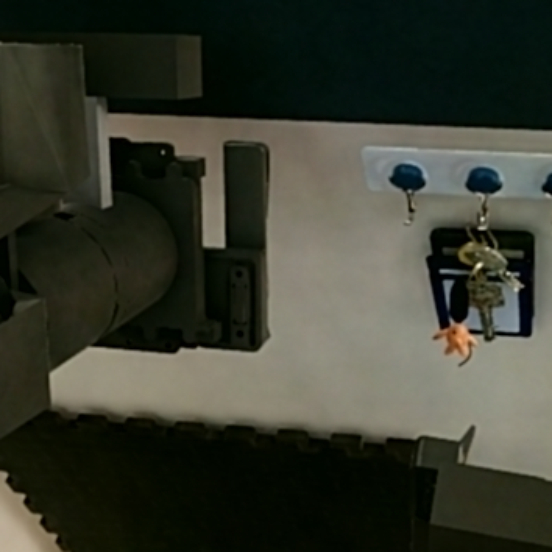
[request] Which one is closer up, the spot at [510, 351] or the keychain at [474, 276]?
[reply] keychain at [474, 276]
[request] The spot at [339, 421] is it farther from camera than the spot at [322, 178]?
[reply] Yes.
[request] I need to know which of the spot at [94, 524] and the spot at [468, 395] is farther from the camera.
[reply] spot at [94, 524]
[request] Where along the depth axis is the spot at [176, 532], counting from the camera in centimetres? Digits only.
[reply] 114.8
